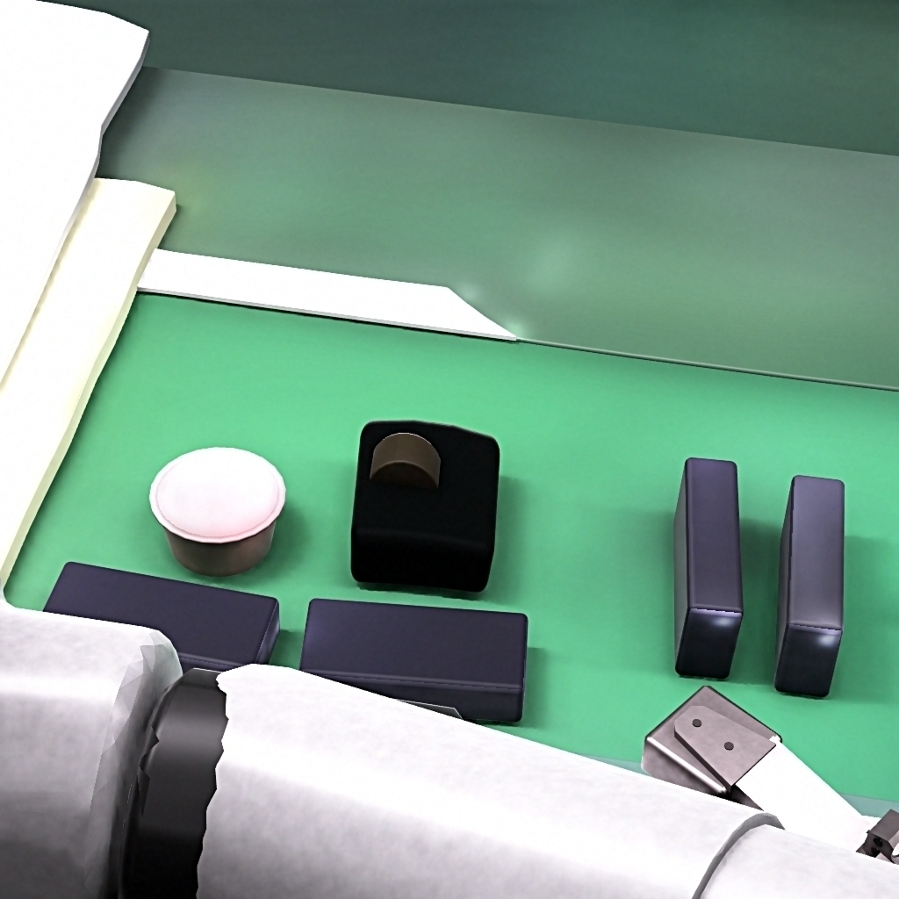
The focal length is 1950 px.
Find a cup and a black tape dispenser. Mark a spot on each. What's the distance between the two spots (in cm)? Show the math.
Cup: at (198, 495), depth: about 125.2 cm
Black tape dispenser: at (433, 485), depth: about 124.7 cm
Difference across the image: about 15.1 cm
Depth difference = 125.2 - 124.7 = 0.5 cm
Straight-line distance = sqrt(difference across the image^2 + depth difference^2) = sqrt(15.1^2 + 0.5^2) = 15.1 cm
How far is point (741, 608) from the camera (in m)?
1.169
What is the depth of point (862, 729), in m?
1.184
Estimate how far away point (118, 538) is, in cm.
127.7
